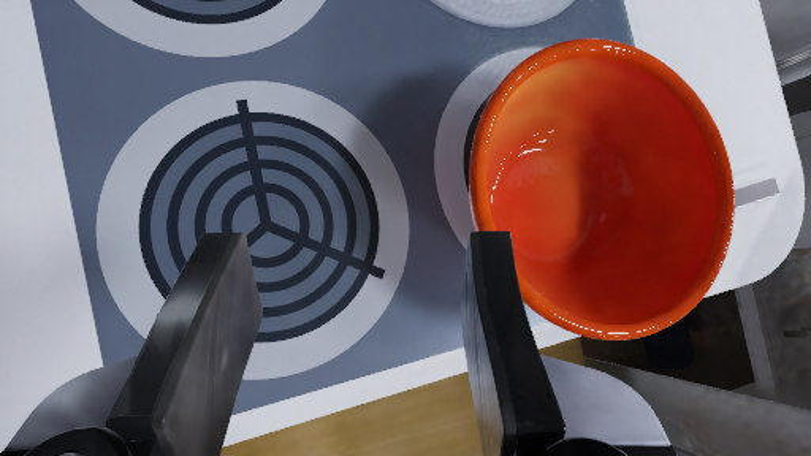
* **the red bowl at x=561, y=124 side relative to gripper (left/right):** Right
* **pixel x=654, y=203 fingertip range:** 17.7cm
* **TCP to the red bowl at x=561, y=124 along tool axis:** 14.1cm
